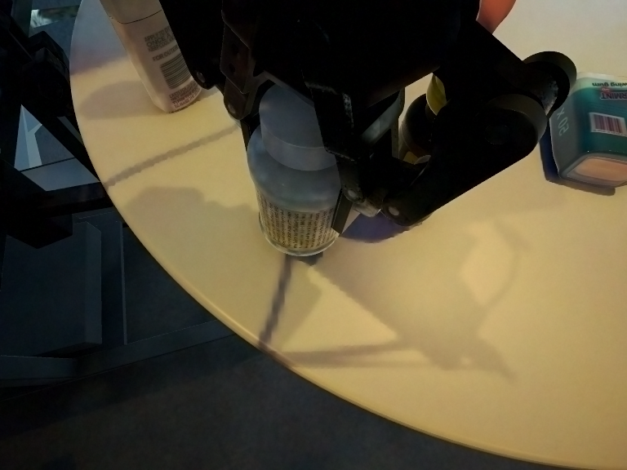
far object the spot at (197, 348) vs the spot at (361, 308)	spot at (197, 348)
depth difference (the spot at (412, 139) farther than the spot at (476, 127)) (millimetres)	93
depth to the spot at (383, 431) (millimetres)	1079
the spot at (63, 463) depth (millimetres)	988
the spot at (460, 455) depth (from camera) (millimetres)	1063
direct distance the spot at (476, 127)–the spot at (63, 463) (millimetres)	1475
